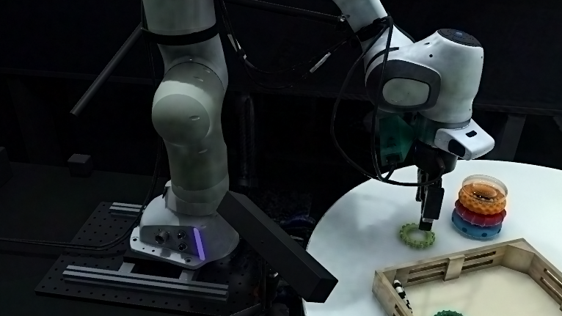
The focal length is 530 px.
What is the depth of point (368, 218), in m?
1.090
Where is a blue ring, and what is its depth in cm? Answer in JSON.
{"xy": [456, 221], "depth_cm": 105.8}
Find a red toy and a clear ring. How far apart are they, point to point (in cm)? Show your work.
Red toy: at (488, 218), depth ≈ 101.7 cm
Clear ring: at (468, 189), depth ≈ 101.5 cm
Offset in the image plane ≈ 6.9 cm
Depth offset = 101.7 - 101.5 = 0.2 cm
Straight-line distance = sqrt(offset in the image plane^2 + depth offset^2) = sqrt(6.9^2 + 0.2^2) = 6.9 cm
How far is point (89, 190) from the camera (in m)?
1.360
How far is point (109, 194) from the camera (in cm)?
134.4
